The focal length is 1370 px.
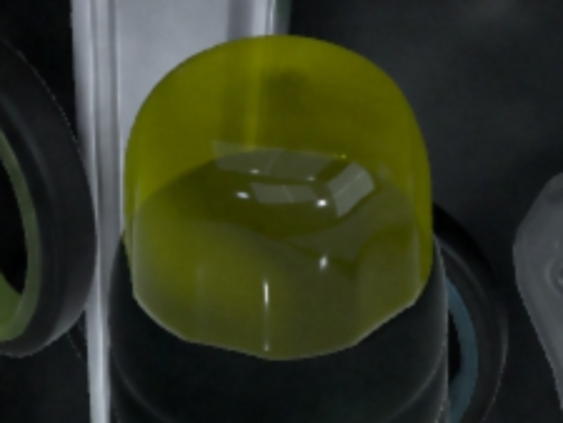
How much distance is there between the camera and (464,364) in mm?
195

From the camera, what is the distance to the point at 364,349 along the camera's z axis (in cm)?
11.1

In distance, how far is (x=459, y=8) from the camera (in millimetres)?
174

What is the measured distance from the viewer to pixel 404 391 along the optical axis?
0.116 meters

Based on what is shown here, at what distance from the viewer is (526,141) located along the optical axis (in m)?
0.183

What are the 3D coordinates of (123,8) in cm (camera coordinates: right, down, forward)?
(-1.9, -2.4, 16.4)

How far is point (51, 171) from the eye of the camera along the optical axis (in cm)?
17.1

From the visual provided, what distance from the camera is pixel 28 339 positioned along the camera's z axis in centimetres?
18.8

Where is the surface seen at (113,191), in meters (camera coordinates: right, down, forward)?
(-0.022, -0.003, 0.181)

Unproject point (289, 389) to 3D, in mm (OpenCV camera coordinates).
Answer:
(1, 14, 110)

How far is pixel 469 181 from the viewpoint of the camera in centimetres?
18.9

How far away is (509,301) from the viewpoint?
0.198 metres
